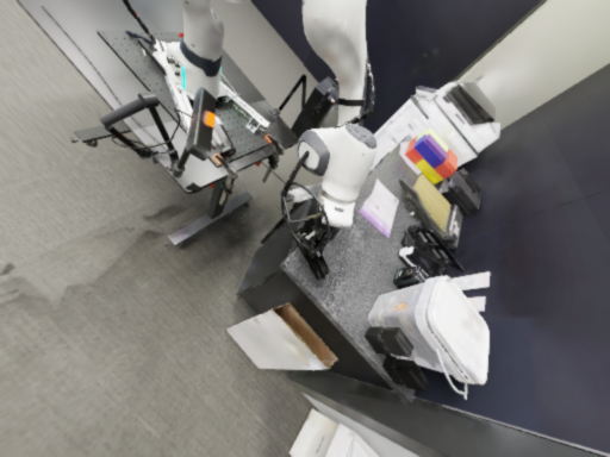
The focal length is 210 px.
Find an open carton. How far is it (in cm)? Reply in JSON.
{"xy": [286, 337], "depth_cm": 83.1}
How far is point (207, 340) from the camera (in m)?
1.180
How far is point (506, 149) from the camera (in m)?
1.641
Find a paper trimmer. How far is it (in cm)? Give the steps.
Position in the image: (427, 210)
Opposite edges: (399, 179), (459, 235)
Size in pixels = sqrt((459 - 399)^2 + (235 - 179)^2) = 82 px
Actual size ≈ 45.0 cm
Distance = focal length * actual size / size in pixels = 210 * 45.0 / 82 = 115.2 cm
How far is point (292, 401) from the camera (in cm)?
126.8
